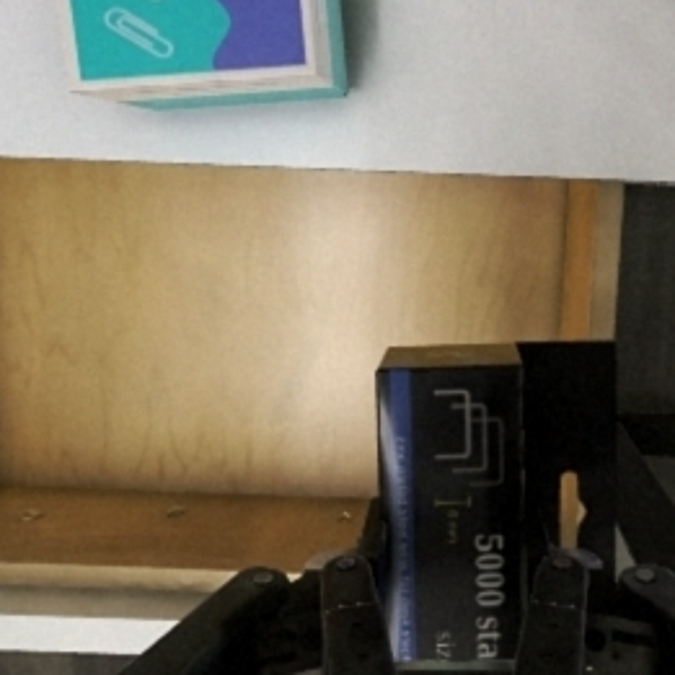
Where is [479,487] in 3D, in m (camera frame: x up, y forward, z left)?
(-0.040, 0.188, -0.042)

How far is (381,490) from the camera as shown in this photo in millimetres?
194

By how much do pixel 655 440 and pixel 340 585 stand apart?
3.384ft

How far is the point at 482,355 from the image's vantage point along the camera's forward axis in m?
0.192

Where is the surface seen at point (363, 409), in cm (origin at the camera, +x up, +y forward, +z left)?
(-4.2, 43.1, -2.2)

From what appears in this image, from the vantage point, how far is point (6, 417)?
473 millimetres

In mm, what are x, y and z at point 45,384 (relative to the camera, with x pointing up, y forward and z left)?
(-24, 463, 173)

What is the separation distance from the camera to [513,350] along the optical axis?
0.196 meters

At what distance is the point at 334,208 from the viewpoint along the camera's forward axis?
0.403 m

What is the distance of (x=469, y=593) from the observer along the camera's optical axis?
19.5 cm

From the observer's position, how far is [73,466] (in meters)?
0.474

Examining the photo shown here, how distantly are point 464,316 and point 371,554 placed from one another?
247mm

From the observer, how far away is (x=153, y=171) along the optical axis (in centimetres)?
41.8

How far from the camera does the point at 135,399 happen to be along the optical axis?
45.5 cm

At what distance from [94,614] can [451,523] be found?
0.804 feet
